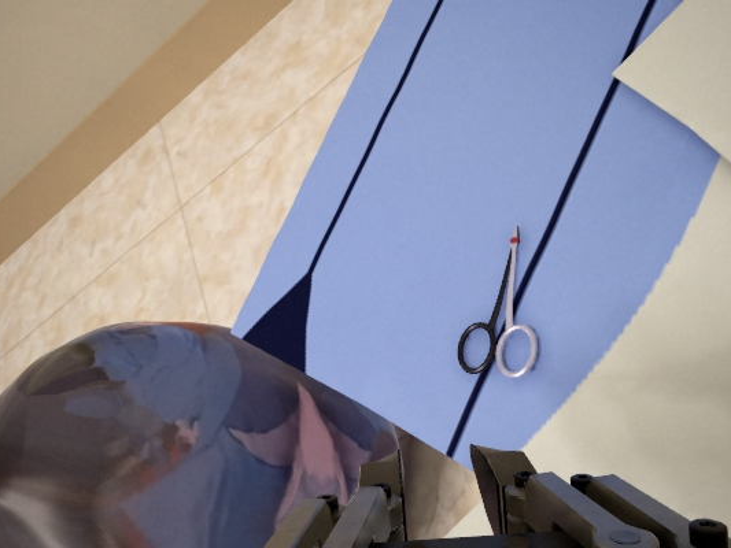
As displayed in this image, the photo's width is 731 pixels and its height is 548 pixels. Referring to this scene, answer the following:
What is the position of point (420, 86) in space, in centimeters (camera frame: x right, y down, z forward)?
(3.3, -11.3, 40.9)

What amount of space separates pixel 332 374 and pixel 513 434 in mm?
115

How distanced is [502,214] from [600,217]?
0.05m

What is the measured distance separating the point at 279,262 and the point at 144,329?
9.72 inches

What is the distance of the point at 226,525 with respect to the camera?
53.2cm

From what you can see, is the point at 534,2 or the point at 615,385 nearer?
the point at 615,385

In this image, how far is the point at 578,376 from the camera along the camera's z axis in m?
0.29

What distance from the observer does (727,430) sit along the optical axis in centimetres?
26.6

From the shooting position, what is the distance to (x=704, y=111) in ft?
0.97

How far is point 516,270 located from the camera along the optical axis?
0.33 metres

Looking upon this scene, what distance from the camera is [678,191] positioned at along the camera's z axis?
294mm

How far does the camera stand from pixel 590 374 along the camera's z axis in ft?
0.95

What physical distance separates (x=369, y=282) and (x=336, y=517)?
9.13 inches

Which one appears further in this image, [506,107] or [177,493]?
[177,493]

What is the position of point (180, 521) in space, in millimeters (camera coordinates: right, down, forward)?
(-137, 184, 507)

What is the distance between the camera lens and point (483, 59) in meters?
0.39

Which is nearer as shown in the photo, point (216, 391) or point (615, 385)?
point (615, 385)

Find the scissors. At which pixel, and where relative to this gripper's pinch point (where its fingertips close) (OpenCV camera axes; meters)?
(505, 373), offset (0.040, -0.016, 0.079)
